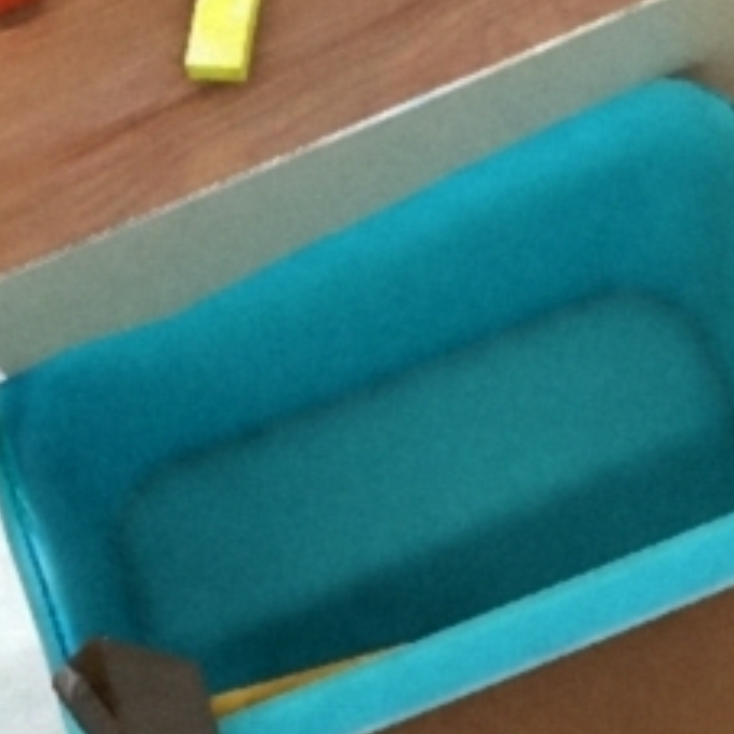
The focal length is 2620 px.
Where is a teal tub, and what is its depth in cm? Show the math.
Pixel: (469, 397)
Edge pixels: (328, 236), (529, 668)
Apparent size = sqrt((529 - 328)^2 + (668 - 236)^2) = 476 px
True size: about 24.0 cm
Distance = focal length * true size / apparent size = 2620 * 24.0 / 476 = 132.1 cm
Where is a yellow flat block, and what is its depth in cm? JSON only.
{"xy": [222, 27], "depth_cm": 134.8}
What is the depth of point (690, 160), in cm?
132.0
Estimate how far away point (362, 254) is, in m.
1.31
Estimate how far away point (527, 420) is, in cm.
138.4
